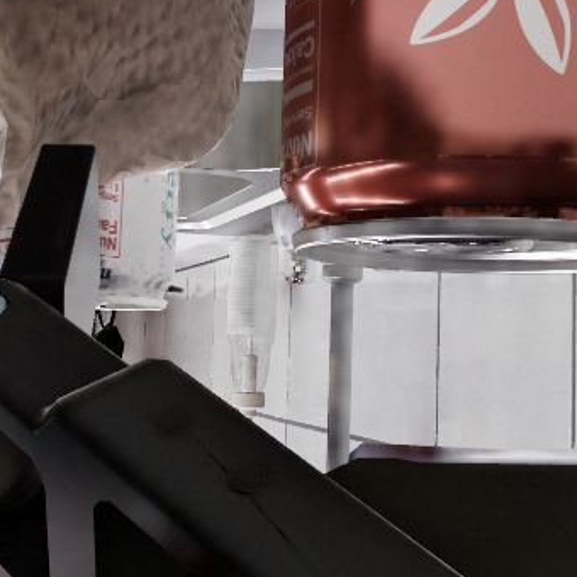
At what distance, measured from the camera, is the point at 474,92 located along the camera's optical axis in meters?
0.141

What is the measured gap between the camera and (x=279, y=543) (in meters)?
0.083

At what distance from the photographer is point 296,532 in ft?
0.277

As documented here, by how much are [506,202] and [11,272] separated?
0.059 meters

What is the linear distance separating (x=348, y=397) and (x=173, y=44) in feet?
2.167

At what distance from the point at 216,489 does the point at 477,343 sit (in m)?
0.774

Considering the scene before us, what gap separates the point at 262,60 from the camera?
43.2cm

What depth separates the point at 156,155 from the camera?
25.2 cm

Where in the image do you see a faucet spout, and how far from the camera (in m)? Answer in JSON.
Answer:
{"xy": [338, 375], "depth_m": 0.889}

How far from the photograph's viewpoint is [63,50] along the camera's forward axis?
0.221 m

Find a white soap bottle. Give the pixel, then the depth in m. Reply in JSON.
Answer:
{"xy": [257, 263], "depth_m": 1.261}

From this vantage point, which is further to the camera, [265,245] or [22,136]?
[265,245]

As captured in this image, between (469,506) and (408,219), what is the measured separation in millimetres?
53

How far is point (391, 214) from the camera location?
0.148 m

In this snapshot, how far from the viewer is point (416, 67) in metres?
0.143

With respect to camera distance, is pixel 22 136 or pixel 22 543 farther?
pixel 22 136

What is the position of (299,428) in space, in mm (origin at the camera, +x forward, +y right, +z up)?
(1249, 11, -145)

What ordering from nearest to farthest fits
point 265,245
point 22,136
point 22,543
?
point 22,543
point 22,136
point 265,245

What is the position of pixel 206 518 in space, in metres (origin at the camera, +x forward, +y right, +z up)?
(0.086, -0.006, -0.016)
